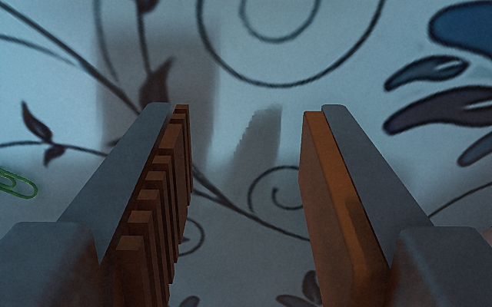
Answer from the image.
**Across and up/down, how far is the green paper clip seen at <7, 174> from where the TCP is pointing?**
70 mm left / 29 mm down

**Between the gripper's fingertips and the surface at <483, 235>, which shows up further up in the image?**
the gripper's fingertips

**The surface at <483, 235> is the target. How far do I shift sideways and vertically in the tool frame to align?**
161 mm right / 149 mm down

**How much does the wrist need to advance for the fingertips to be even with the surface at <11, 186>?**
~41 mm

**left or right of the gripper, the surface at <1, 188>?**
left

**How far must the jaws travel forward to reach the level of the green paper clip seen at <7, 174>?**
~40 mm

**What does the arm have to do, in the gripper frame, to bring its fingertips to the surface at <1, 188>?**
73 mm left / 35 mm down / 41 mm forward

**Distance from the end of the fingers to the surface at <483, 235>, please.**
~274 mm

